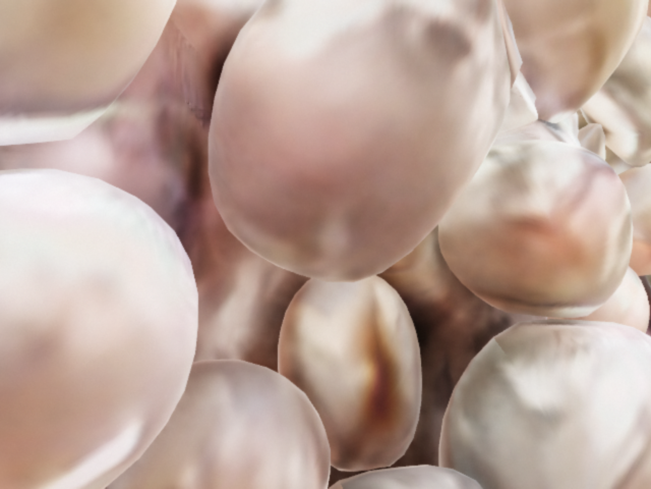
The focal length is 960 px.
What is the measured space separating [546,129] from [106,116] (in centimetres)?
20.2

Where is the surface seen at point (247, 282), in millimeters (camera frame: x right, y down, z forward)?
(-24, 12, 293)

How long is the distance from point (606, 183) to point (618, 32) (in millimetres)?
92

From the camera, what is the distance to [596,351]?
295mm

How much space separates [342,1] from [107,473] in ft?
0.361

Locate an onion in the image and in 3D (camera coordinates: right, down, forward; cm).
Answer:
(549, 224), at (7.0, -0.6, 30.0)

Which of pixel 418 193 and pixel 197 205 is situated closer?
pixel 418 193

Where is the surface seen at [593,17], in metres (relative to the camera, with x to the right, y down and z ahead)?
(0.099, -0.084, 0.357)

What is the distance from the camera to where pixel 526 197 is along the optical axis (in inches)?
11.72

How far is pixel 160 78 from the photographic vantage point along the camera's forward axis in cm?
21.7

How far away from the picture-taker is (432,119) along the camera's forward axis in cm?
21.5

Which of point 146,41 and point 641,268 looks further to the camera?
point 641,268

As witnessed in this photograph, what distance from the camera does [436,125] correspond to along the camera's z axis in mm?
216

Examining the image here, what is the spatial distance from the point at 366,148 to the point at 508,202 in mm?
97

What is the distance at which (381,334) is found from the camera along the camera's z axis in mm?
300

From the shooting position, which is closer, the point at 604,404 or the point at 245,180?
the point at 245,180

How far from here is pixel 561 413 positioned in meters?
0.284

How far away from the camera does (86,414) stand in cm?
15.8
